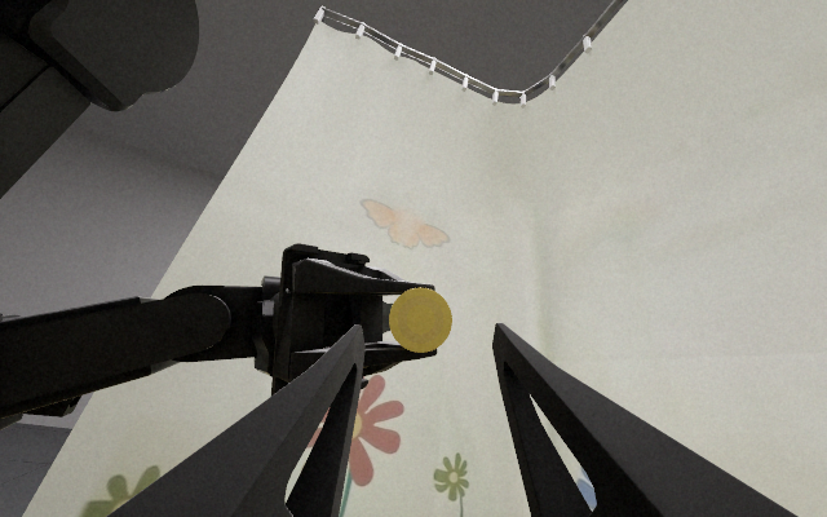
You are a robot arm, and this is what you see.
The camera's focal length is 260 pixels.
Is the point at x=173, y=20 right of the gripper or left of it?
Left
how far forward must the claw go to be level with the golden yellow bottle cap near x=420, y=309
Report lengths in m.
0.012 m
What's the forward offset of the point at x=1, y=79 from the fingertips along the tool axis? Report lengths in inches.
4.7 in
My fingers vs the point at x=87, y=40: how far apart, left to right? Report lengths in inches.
Left by 9.6 in
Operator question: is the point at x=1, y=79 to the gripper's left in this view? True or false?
True
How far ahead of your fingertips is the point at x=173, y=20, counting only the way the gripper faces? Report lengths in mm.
228 mm
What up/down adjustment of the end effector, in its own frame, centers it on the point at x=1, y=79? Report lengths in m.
Up by 0.101 m
